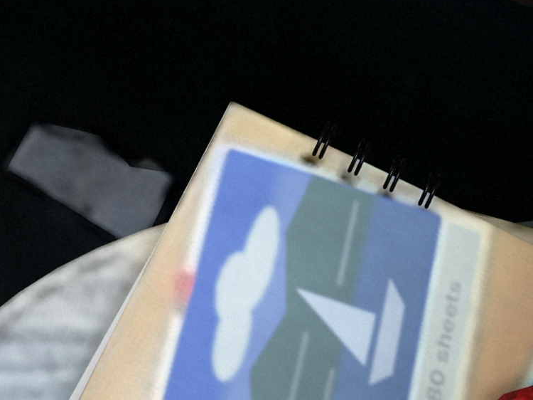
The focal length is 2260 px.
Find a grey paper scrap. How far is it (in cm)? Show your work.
Location: (89, 188)
Opposite edges: (19, 144), (159, 212)
Apparent size = √((159 - 19)² + (212 - 144)²) = 156 px
Real size ≈ 8.2 cm
Depth = focal length × real size / apparent size = 2260 × 8.2 / 156 = 118.8 cm
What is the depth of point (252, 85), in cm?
124.6
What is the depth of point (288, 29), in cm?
127.4
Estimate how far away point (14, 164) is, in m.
1.182
